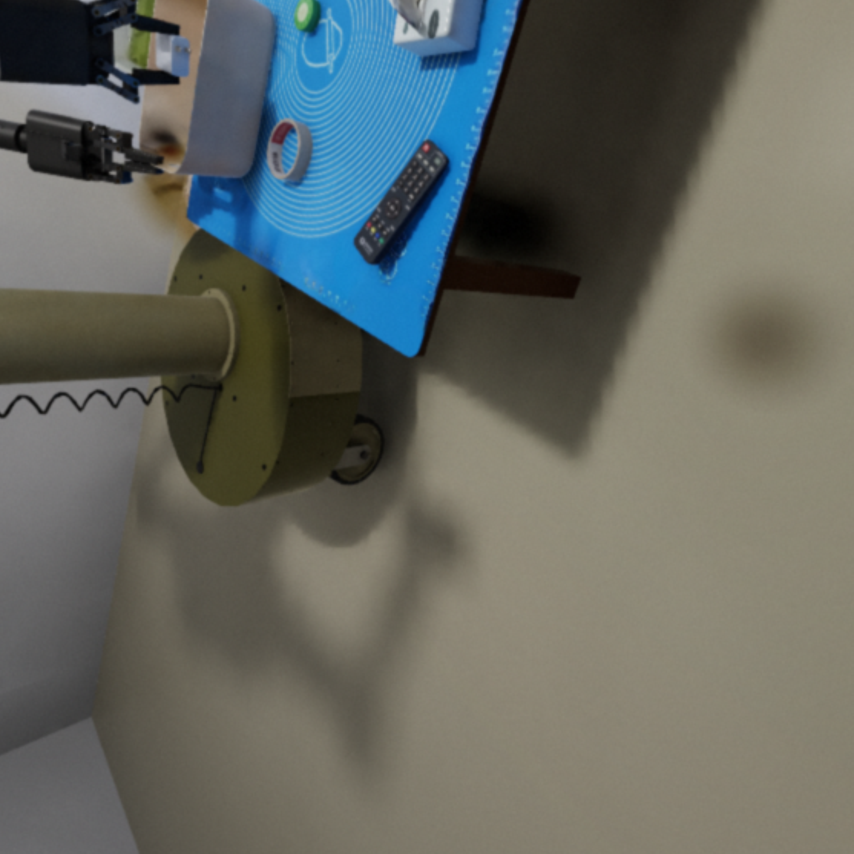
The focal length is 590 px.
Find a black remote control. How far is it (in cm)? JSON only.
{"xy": [391, 218], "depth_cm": 68.3}
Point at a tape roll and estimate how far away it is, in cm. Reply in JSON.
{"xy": [281, 137], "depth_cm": 87.3}
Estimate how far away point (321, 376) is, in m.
1.06
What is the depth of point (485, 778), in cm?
117.2
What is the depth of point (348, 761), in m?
1.48
